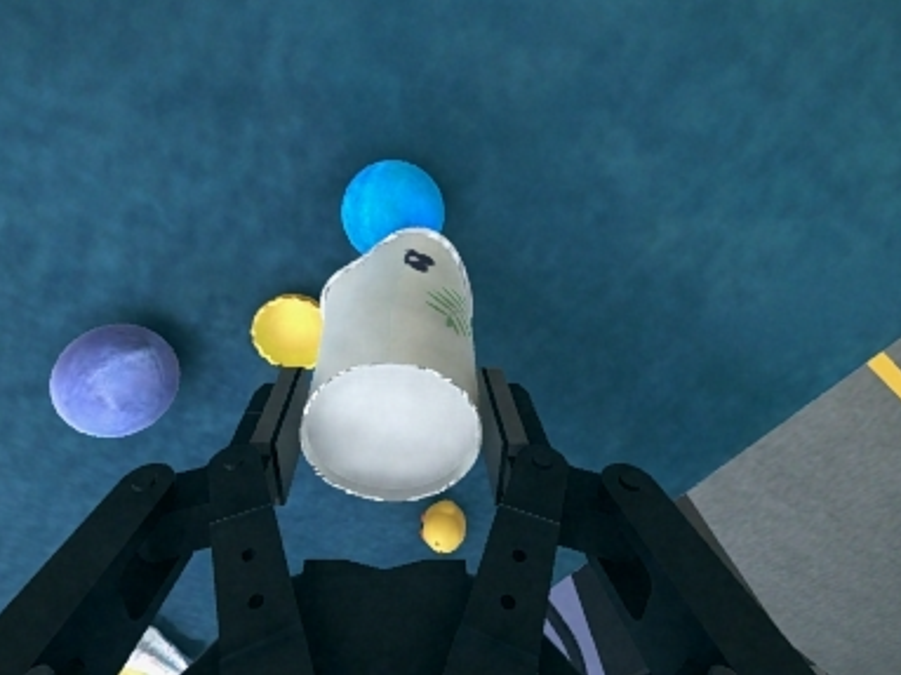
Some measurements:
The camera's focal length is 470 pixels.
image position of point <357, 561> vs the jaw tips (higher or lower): lower
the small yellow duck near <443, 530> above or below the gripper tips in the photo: below
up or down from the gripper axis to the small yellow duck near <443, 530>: down
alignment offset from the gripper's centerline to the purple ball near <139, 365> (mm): left by 134; down by 44
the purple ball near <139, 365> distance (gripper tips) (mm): 164
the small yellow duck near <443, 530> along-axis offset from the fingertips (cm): 10
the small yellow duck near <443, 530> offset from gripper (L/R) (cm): right by 3
